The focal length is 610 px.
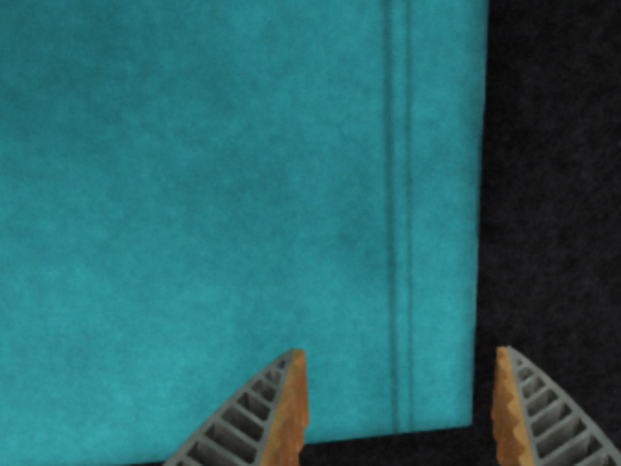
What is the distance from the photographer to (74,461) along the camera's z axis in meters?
0.148

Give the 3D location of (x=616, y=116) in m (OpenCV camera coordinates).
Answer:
(0.063, -0.024, 0.115)

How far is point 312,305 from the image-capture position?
0.130 meters

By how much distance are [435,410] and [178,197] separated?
0.247 ft

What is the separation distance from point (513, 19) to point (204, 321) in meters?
0.087

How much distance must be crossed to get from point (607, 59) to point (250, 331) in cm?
9.2

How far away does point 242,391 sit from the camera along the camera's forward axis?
98 mm

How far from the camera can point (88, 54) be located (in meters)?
0.110

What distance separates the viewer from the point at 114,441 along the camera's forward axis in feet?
0.478

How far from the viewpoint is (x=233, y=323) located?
0.133 meters

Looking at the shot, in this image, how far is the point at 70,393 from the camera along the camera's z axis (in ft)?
0.460

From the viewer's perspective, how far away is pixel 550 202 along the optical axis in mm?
123

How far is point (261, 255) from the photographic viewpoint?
0.413 ft

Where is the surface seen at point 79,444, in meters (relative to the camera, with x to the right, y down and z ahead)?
(-0.048, 0.045, 0.146)

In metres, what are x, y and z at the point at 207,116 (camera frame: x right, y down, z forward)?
(-0.017, -0.021, 0.114)
